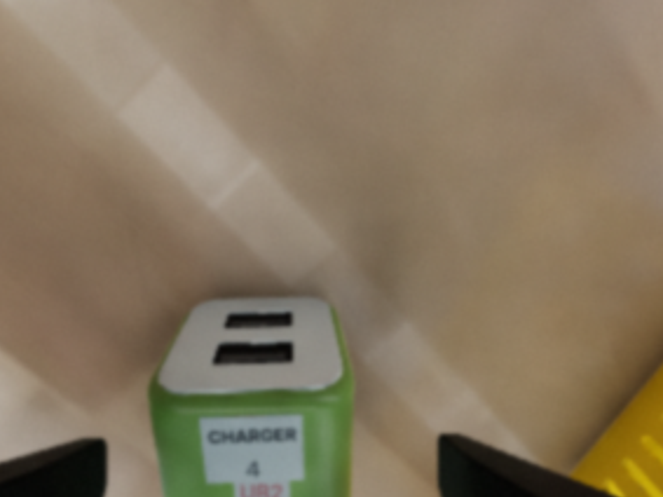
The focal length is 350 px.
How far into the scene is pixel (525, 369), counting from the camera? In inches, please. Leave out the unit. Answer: 3.7
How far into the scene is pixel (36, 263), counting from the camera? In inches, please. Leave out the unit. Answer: 2.8
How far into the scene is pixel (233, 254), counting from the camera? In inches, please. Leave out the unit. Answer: 3.0
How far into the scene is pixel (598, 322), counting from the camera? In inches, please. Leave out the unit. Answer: 3.7
